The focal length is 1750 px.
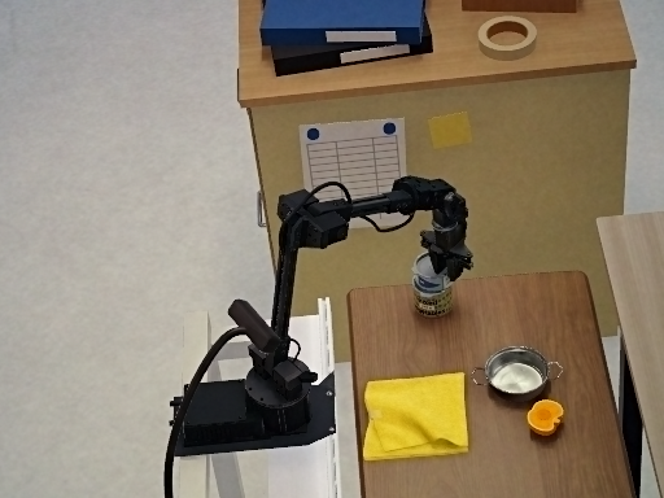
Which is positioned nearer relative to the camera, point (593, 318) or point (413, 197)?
point (413, 197)

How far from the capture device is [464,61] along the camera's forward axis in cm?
326.6

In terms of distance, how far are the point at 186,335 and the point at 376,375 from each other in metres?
0.327

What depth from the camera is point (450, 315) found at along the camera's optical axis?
2.810m

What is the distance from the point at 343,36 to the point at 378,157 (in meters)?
0.253

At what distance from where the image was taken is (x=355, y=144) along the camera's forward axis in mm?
3339

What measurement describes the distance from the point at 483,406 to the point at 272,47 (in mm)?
945

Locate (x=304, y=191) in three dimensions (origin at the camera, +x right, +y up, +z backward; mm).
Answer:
(-40, 83, -2511)

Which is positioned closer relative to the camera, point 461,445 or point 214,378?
point 461,445

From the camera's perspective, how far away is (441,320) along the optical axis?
2.803m

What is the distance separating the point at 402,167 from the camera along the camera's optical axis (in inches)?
133.23

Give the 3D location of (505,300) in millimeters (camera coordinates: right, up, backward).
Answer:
(280, -83, -2824)

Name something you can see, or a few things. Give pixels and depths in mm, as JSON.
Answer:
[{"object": "orange toy pumpkin", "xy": [545, 420], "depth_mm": 2593}, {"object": "yellow cloth", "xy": [415, 433], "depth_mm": 2624}, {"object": "silver metal pot", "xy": [515, 379], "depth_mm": 2695}]

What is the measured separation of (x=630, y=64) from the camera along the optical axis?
3228 millimetres

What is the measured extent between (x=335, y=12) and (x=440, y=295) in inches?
29.38

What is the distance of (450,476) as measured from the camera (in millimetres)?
2567

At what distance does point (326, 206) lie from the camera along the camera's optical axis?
2489 mm

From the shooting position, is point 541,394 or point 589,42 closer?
point 541,394
